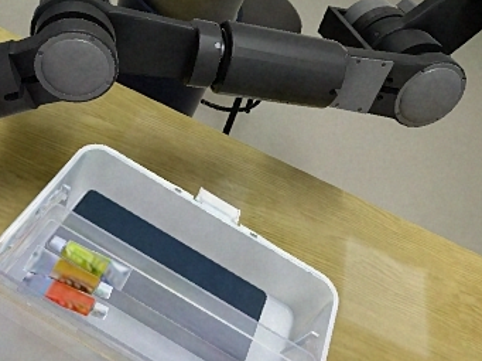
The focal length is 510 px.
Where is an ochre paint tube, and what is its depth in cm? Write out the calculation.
Position in the image: (85, 281)
Edge pixels: (31, 257), (96, 290)
Apparent size = sqrt((96 - 31)^2 + (290 - 257)^2) = 73 px
True size: about 5.3 cm
Distance = focal length * true size / apparent size = 510 * 5.3 / 73 = 37.0 cm
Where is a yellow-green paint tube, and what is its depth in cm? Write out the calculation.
Position in the image: (78, 252)
Edge pixels: (62, 248), (126, 280)
Apparent size = sqrt((126 - 62)^2 + (280 - 248)^2) = 72 px
True size: about 5.3 cm
Distance = focal length * true size / apparent size = 510 * 5.3 / 72 = 37.5 cm
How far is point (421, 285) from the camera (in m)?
0.610
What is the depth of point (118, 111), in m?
0.602
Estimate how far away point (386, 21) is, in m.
0.517
